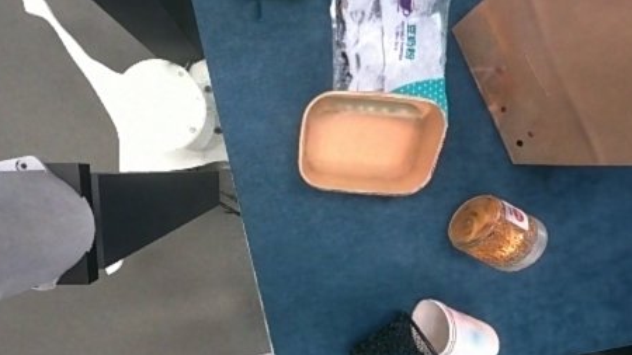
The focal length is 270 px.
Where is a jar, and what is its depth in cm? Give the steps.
Position in the image: (500, 225)
Edges: (479, 259), (506, 203)
Apparent size = sqrt((506 - 479)^2 + (259 - 203)^2) = 62 px
True size ≈ 7.7 cm
Distance from the camera = focal length * true size / apparent size = 270 * 7.7 / 62 = 33.5 cm
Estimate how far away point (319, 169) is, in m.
0.364
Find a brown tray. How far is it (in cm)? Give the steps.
Position in the image: (389, 126)
Edges: (299, 137), (440, 148)
Apparent size = sqrt((440 - 299)^2 + (148 - 137)^2) = 141 px
True size ≈ 16.7 cm
Distance from the camera = focal length * true size / apparent size = 270 * 16.7 / 141 = 32.0 cm
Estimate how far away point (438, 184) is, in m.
0.386
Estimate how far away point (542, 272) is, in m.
0.404
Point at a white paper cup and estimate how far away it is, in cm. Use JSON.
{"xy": [475, 333], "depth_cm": 35.4}
